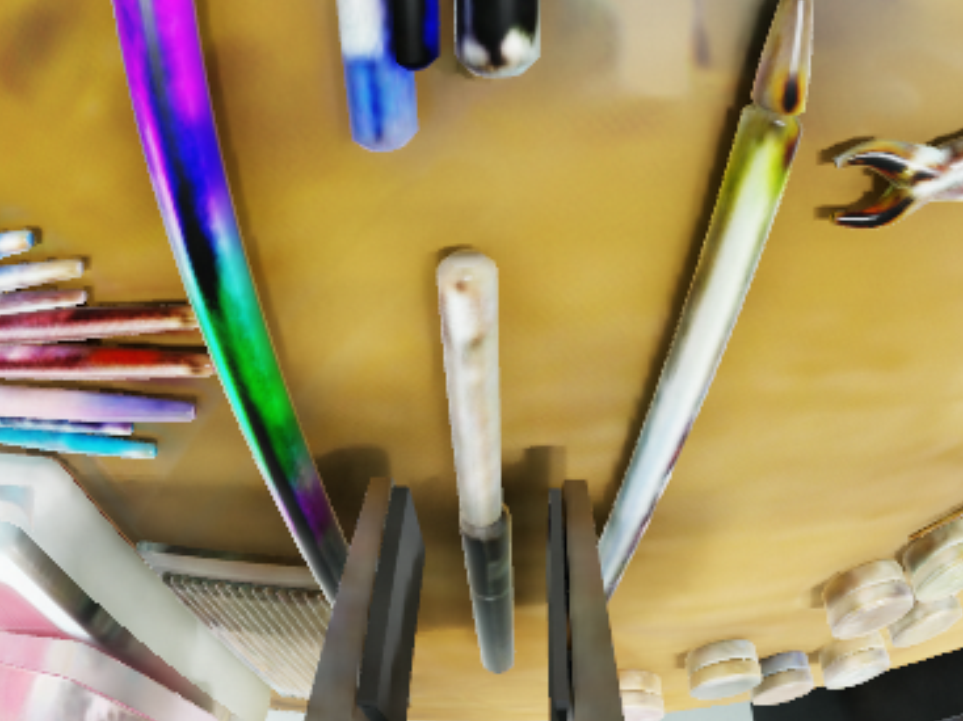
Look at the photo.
How far do the arm's fingertips sit from the point at (169, 583)?
[A] 0.11 m [B] 0.05 m [C] 0.02 m [D] 0.01 m
[A]
left or right of the gripper, the point at (586, 470)?
[A] left [B] right
[B]
